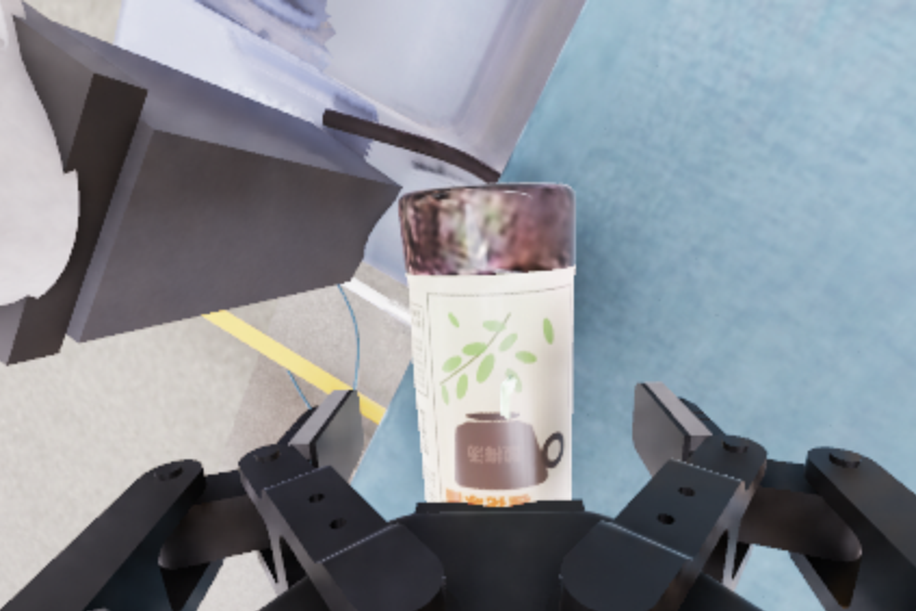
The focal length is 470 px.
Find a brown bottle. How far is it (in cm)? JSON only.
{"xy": [492, 271], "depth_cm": 15.4}
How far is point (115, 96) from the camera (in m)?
0.224
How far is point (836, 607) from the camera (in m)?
0.085
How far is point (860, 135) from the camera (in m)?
0.177
